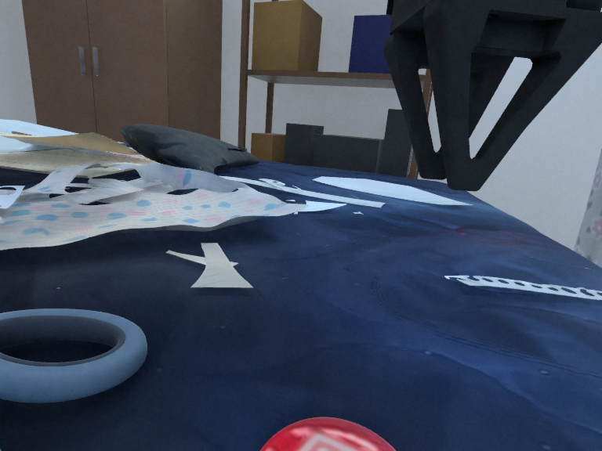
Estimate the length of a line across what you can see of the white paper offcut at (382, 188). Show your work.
Real span ≈ 21.1 cm
Edges: (316, 177), (462, 202)
Span in the image = √((462 − 316)² + (202 − 177)²) = 148 px
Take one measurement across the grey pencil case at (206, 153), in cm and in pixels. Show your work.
Real span ≈ 22.3 cm
Edges: (123, 137), (256, 163)
Span in the image = √((256 − 123)² + (163 − 137)²) = 136 px
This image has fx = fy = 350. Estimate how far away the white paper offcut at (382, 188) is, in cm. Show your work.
Depth = focal length × real span / span in the image = 350 × 21.1 / 148 = 49.9 cm
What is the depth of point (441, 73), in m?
0.14
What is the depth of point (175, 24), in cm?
176.7
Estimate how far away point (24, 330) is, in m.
0.12
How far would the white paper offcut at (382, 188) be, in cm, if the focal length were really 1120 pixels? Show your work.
Depth = focal length × real span / span in the image = 1120 × 21.1 / 148 = 159.7 cm
